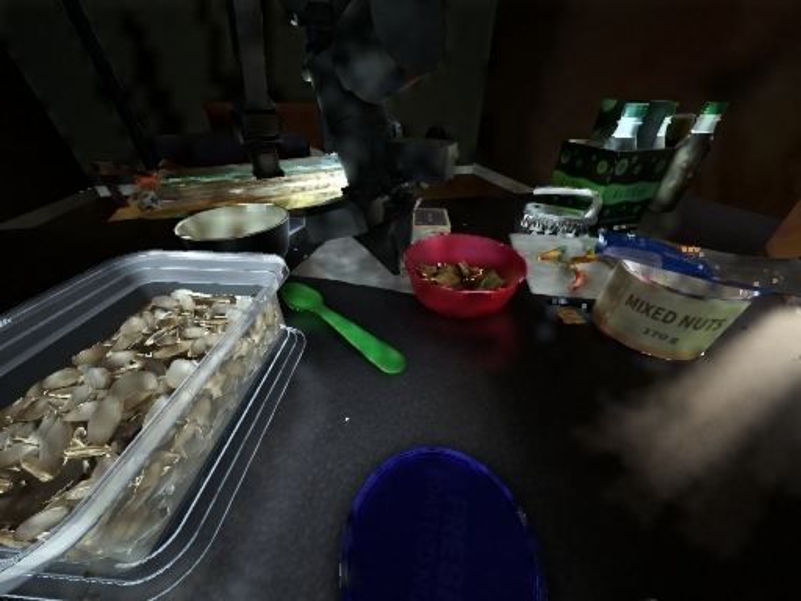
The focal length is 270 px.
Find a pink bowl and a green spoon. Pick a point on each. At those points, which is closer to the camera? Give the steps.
Pink bowl: pixel (507, 260), depth ~ 29.4 cm
Green spoon: pixel (379, 348), depth ~ 22.5 cm
Comparison: 22.5 < 29.4
Closer: green spoon
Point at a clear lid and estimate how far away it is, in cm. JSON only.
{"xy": [147, 583], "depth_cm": 11.7}
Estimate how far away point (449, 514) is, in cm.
13.5
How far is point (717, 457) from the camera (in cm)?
16.2
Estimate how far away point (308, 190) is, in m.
0.682
